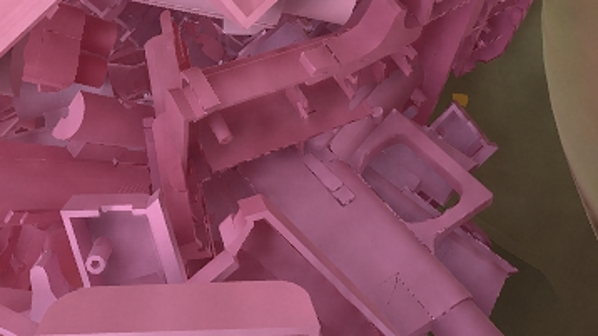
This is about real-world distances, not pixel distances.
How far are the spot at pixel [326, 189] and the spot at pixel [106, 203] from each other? Roughly 3.6 in.
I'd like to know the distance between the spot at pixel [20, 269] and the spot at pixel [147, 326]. ~6.0 in
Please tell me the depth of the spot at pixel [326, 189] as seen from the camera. The depth is 7.8 in.
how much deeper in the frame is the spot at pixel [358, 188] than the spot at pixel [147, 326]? Depth difference is 4.5 in.
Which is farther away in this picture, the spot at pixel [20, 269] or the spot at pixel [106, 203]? The spot at pixel [20, 269], it's more distant.
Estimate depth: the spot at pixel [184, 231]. I'd say 6.1 in.
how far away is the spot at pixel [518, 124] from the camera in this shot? Around 9.7 in.
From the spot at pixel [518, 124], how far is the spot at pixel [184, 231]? Straight line: 6.2 in.
